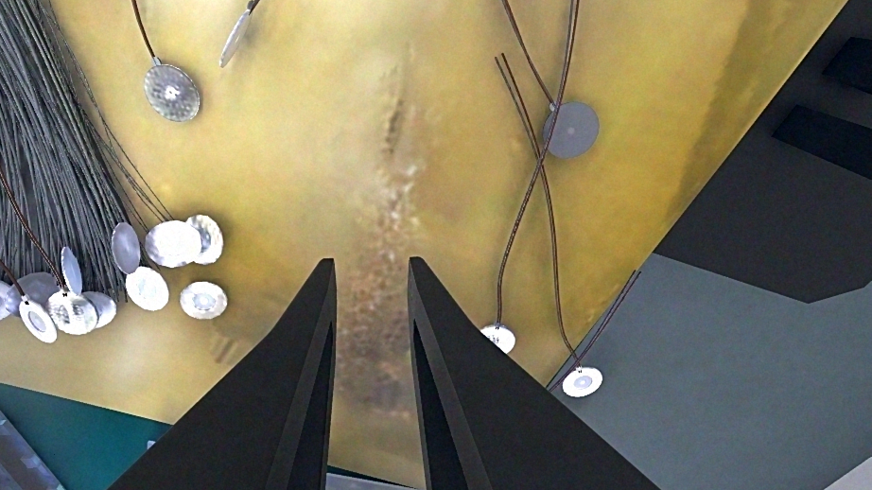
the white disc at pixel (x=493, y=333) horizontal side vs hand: right
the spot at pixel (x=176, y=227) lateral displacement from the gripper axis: 2.3 inches to the left
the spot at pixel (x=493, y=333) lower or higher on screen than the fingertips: lower
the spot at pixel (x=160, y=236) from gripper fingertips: 2.7 inches
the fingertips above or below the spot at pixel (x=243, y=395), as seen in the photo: above
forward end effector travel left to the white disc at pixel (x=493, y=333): 0.8 inches
